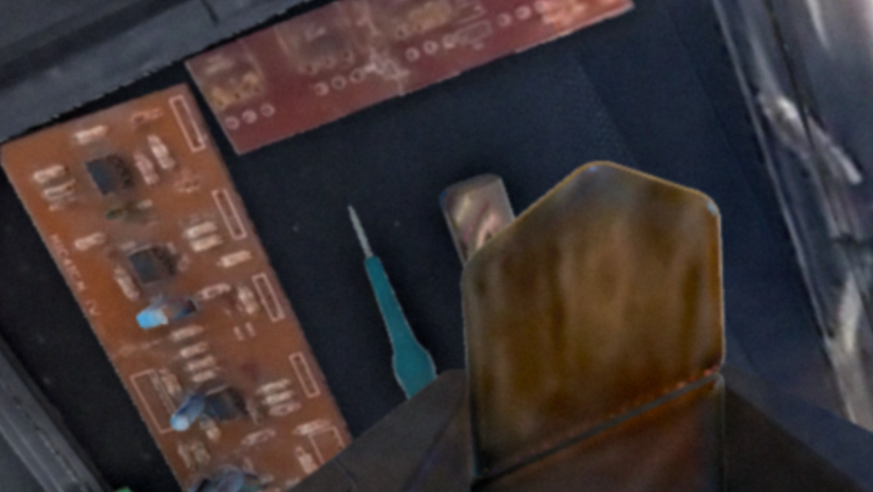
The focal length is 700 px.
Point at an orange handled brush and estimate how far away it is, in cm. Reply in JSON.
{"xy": [595, 340], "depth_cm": 9.9}
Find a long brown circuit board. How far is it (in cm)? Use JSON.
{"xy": [210, 323], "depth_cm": 19.5}
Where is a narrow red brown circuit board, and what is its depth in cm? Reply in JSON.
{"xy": [373, 41], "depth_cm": 17.5}
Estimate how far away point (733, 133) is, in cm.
19.0
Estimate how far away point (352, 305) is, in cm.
19.8
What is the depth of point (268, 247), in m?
0.191
